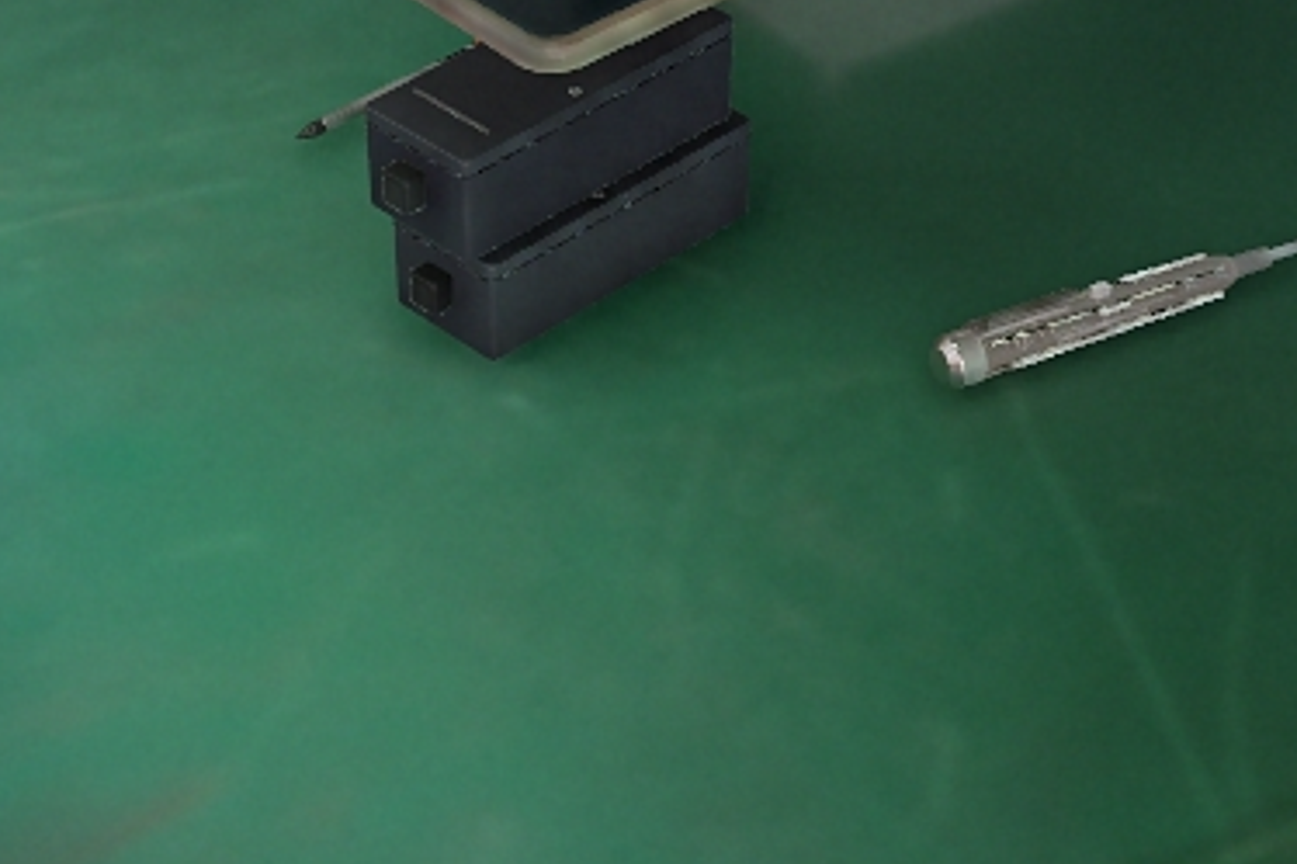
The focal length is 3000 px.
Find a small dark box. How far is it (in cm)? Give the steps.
Location: (577, 157)
Edges: (371, 200), (724, 119)
Size in pixels = √((724 - 371)² + (200 - 119)²) = 362 px
Physical size ≈ 10.8 cm
Distance from the camera = focal length × physical size / size in pixels = 3000 × 10.8 / 362 = 89.5 cm
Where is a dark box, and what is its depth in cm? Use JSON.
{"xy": [664, 209], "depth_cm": 86.1}
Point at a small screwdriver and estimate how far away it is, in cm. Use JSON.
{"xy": [955, 359], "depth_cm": 81.2}
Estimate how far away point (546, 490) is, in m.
0.804
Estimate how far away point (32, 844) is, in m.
0.720
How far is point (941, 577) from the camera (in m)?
0.767
